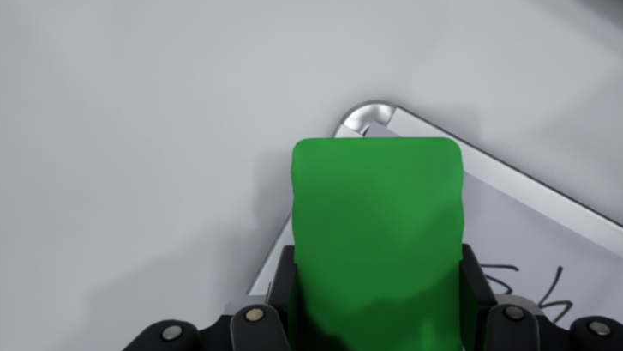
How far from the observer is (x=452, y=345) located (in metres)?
0.132

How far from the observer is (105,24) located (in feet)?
0.723

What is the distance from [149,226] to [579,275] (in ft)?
0.664

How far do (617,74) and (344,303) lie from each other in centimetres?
17.1

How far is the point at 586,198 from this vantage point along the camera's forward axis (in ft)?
0.621

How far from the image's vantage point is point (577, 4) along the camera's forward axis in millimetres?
190

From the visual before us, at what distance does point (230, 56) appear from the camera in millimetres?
212

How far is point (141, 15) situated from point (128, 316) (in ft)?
0.483

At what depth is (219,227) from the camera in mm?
213

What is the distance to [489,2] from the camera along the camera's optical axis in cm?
19.5

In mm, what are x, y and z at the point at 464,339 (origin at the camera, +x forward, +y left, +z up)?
(125, -47, -50)

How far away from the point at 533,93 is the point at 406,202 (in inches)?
4.23

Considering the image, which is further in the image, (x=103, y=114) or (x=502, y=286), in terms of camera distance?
(x=103, y=114)

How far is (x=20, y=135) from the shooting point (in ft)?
0.741

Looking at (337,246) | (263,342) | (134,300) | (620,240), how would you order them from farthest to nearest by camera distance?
(134,300)
(620,240)
(337,246)
(263,342)

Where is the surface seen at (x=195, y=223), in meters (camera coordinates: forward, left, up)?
(0.214, 0.055, -0.023)

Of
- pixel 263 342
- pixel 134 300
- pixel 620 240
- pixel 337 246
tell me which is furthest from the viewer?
pixel 134 300

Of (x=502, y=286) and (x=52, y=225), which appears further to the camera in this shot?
(x=52, y=225)

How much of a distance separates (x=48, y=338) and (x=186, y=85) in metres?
0.140

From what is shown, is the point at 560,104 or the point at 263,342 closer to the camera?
the point at 263,342

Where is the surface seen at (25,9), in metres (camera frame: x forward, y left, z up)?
(0.226, 0.141, 0.083)

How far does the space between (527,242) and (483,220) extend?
2.2 centimetres

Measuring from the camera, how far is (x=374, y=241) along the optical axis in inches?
5.32
